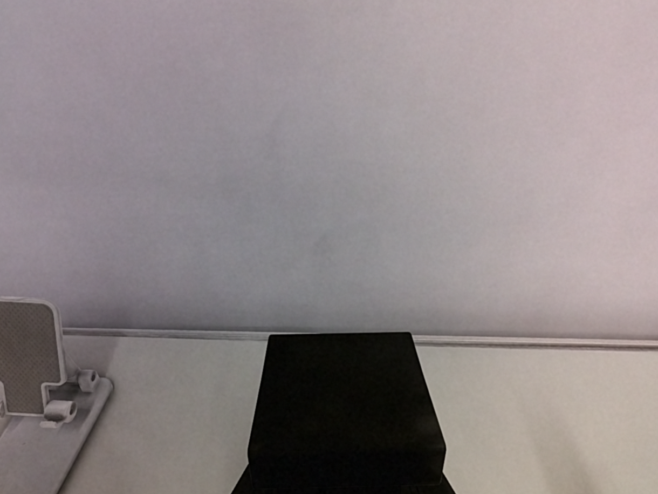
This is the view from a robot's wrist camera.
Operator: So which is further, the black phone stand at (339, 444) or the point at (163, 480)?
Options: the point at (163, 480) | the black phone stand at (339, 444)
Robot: the point at (163, 480)
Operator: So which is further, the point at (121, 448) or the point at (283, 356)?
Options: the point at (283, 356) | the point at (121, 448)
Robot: the point at (121, 448)
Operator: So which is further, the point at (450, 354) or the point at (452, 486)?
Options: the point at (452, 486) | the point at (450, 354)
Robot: the point at (450, 354)
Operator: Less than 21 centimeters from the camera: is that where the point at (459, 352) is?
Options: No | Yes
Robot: No
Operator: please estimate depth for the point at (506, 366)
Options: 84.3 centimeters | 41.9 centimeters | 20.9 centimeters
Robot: 41.9 centimeters
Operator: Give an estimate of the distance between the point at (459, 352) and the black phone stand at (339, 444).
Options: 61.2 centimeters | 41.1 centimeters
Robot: 41.1 centimeters
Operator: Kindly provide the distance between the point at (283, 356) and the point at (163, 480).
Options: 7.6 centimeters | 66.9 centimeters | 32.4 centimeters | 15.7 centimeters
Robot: 32.4 centimeters
